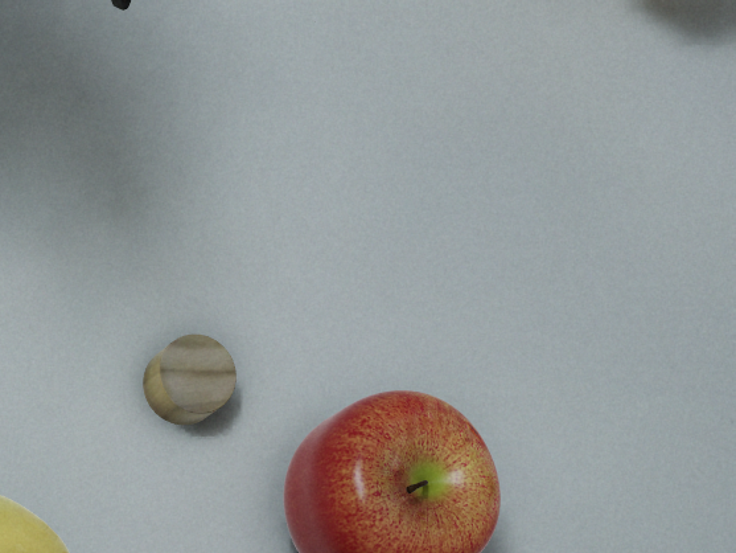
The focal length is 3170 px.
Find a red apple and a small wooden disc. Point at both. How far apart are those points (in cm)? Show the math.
Red apple: pixel (382, 494), depth ≈ 117.1 cm
Small wooden disc: pixel (186, 389), depth ≈ 121.2 cm
Gap across the image ≈ 8.2 cm
Depth gap = 121.2 − 117.1 = 4.1 cm
Total distance = √(gap across the image² + depth gap²) = √(8.2² + 4.1²) = 9.2 cm
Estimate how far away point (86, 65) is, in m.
1.26
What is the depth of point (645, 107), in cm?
133.5
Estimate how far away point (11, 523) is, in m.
1.08
